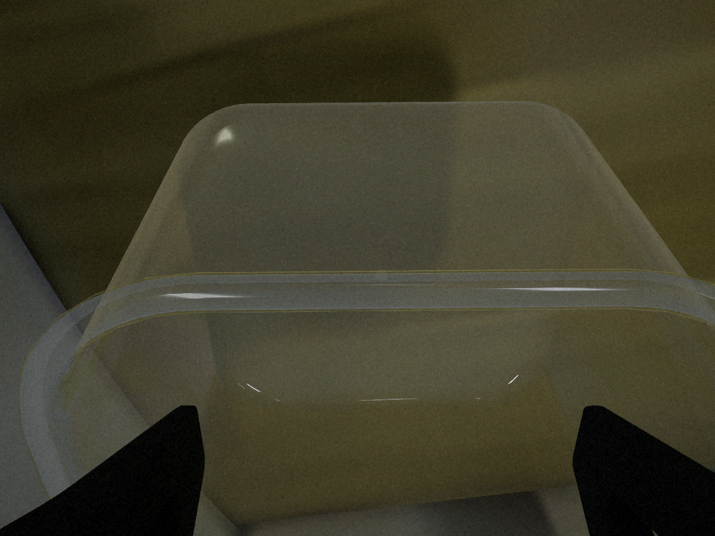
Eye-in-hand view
The spot at pixel 193,460 sits 10.0 cm from the camera.
Of the spot at pixel 85,491 and the spot at pixel 8,301, the one with the larger depth is the spot at pixel 8,301.
The camera's distance to the spot at pixel 12,407 is greater than its distance to the spot at pixel 108,514 by 10.2 cm.
The distance of the spot at pixel 193,460 from the spot at pixel 33,523 is about 3.8 cm.
